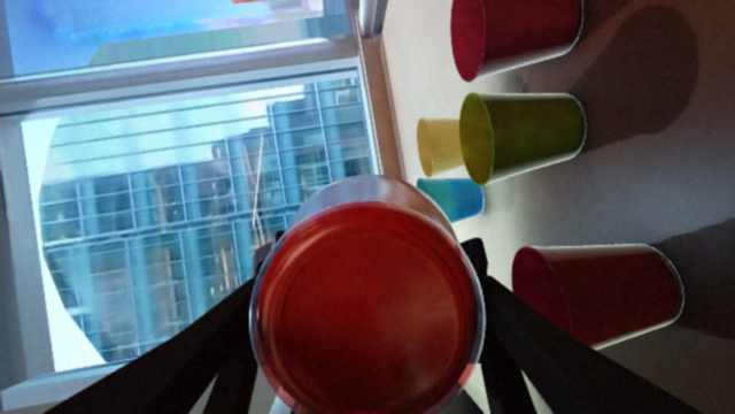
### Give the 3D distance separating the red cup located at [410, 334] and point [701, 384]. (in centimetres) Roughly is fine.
26 centimetres

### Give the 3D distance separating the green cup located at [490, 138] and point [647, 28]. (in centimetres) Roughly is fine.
14 centimetres

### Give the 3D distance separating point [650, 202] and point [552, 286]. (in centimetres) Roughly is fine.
9 centimetres

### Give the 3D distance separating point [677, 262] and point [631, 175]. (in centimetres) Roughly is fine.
6 centimetres

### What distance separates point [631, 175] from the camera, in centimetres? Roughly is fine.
28 centimetres

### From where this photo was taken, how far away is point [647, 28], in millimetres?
247 millimetres

